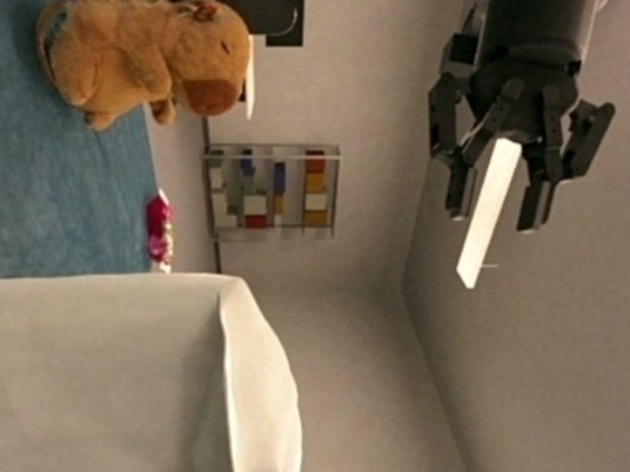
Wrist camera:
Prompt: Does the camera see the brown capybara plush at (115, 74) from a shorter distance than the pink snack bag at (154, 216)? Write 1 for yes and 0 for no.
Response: 1

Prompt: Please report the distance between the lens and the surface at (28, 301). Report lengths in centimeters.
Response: 10.7 cm.

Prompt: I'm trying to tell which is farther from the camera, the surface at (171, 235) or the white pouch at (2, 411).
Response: The surface at (171, 235).

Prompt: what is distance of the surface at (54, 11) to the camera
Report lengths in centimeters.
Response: 45.9 cm.

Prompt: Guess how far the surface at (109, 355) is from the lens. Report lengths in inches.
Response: 4.0 in.

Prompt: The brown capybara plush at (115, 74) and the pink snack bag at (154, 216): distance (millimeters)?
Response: 398 mm.

